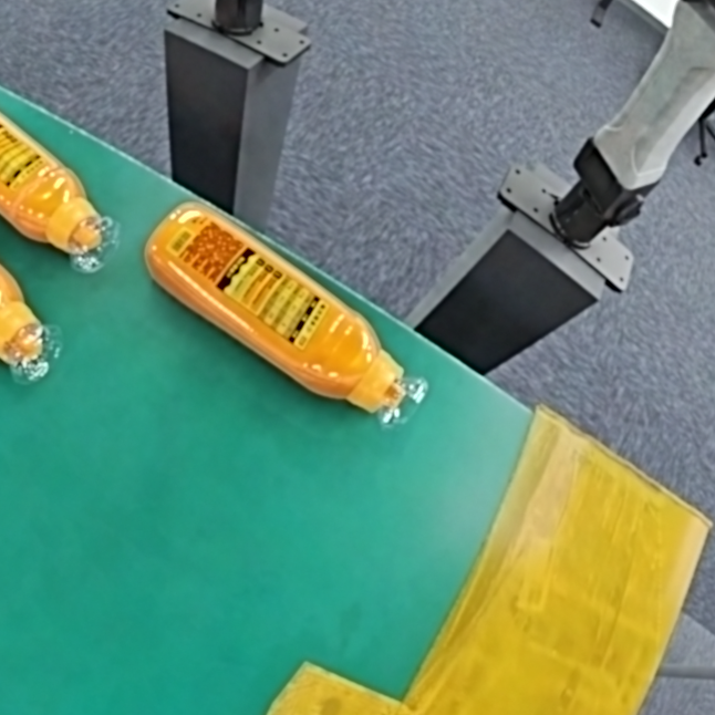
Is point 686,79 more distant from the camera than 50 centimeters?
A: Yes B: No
B
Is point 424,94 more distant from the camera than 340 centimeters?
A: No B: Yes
A
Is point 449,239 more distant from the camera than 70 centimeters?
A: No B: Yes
B
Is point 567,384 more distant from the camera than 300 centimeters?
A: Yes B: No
B
